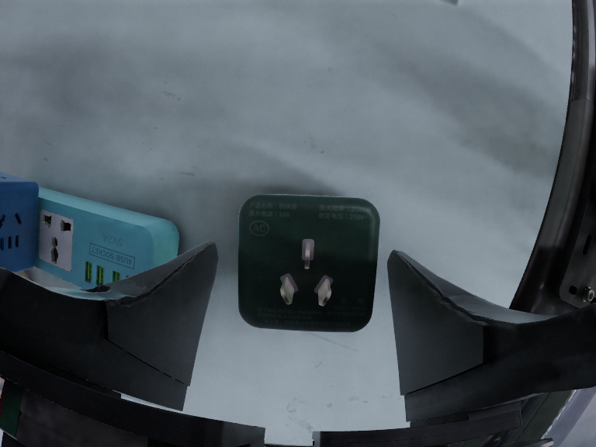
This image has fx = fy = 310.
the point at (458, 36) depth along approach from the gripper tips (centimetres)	12.3
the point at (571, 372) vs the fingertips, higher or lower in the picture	lower
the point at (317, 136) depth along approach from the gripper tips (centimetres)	6.7
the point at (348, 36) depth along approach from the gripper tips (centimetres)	11.4
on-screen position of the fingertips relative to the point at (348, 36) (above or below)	below
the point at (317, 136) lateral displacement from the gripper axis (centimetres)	0.5 to the right
